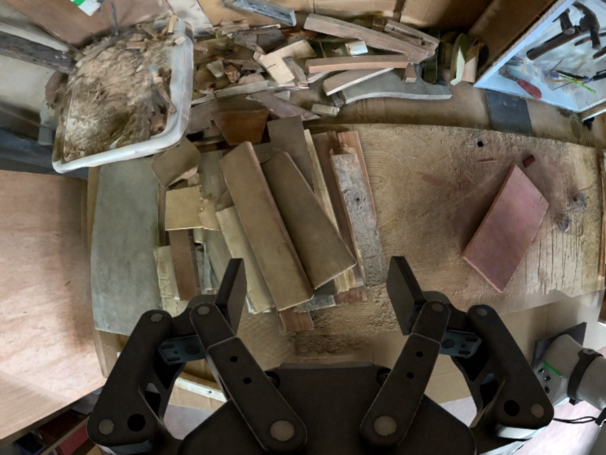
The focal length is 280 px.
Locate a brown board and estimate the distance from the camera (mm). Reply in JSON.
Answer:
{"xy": [278, 253], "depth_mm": 402}

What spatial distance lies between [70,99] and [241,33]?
0.43m

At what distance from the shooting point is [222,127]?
49.1cm

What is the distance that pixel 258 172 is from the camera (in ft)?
1.31

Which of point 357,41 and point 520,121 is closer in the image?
point 357,41

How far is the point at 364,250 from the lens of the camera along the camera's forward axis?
46.1 cm

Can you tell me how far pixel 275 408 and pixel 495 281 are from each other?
59.8 cm

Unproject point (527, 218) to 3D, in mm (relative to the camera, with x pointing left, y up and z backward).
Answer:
(-497, 20, -489)

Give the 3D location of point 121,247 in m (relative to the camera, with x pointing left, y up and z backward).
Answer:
(0.396, -0.044, -0.528)

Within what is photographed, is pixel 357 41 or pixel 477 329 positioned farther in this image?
pixel 357 41

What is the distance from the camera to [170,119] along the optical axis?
431mm

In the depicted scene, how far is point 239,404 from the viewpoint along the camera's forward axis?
0.06 meters

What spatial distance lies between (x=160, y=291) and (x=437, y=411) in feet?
1.89

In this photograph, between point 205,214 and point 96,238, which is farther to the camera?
point 96,238

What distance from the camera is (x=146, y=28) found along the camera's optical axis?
15.66 inches

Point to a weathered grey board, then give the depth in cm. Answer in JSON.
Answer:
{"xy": [354, 177], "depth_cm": 46.3}

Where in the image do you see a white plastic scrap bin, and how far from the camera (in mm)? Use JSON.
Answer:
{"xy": [184, 122], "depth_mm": 428}

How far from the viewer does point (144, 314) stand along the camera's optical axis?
0.10 meters

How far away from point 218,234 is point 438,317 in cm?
48.7

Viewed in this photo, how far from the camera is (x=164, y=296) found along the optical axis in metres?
0.52

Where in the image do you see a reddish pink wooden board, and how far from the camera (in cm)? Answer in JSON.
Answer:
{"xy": [507, 238], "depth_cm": 49.1}

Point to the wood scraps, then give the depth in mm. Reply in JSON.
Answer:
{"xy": [98, 97], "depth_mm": 409}
